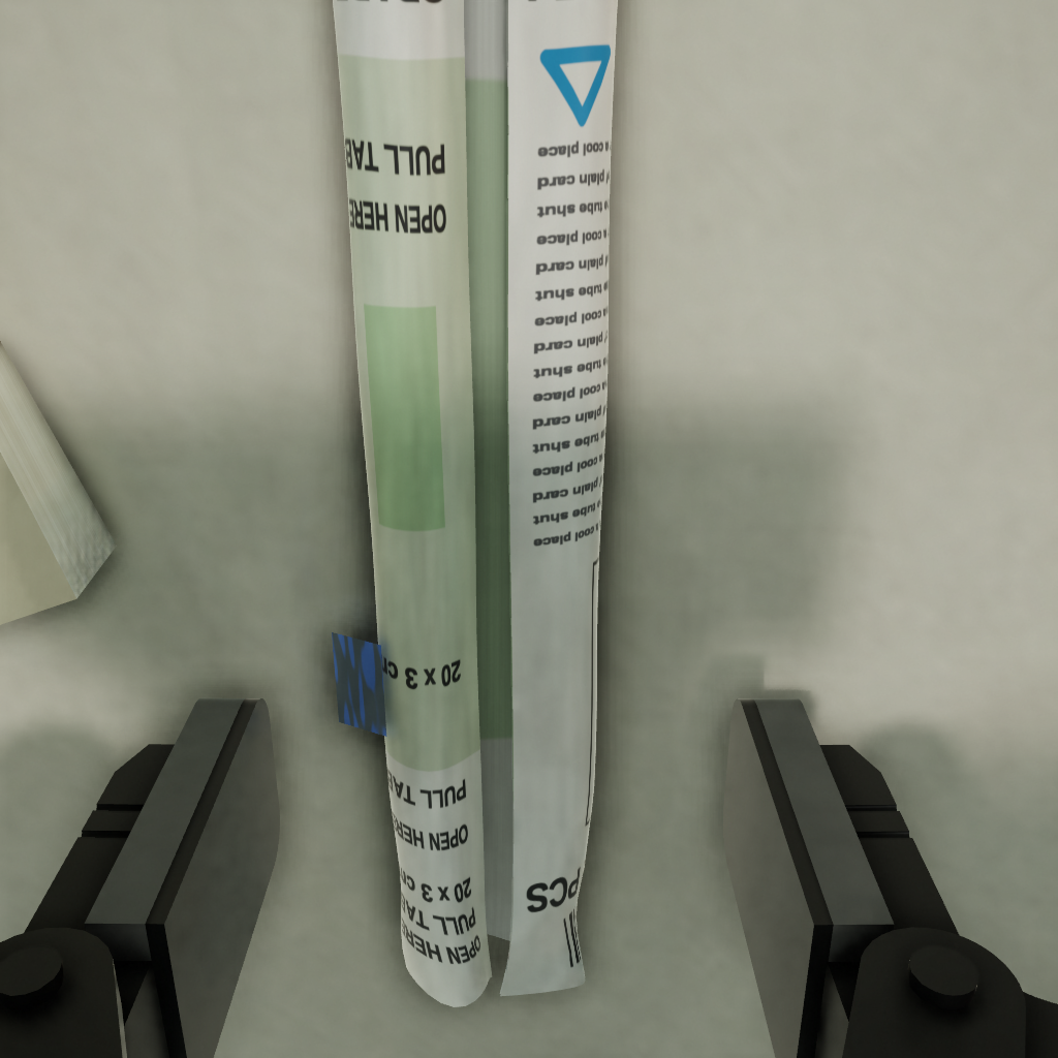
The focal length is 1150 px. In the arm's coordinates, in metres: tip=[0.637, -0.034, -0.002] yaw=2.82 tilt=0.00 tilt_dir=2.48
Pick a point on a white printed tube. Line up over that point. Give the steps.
White printed tube: pixel (490, 184)
Going straight down, the gripper lands at: (502, 707)
Gap right in the image ≈ -0.001 m
Gap up in the image ≈ 0.063 m
Image right, in the arm's axes = (cos(yaw), sin(yaw)) = (cos(2.82), sin(2.82)) = (-0.949, 0.316)
Image up, in the arm's axes = (-sin(yaw), cos(yaw)) = (-0.316, -0.949)
Move = gap right × image right + gap up × image up = -0.001 × (-0.949, 0.316) + 0.063 × (-0.316, -0.949) = (-0.019, -0.060) m
New position = tip + move = (0.637, -0.034) + (-0.019, -0.060) = (0.618, -0.094) m
Distance to move = √((-0.019)² + (-0.060)²) = 0.063 m
Lined up already (within 0.02 m)? 0.063 ≥ 0.02, so no
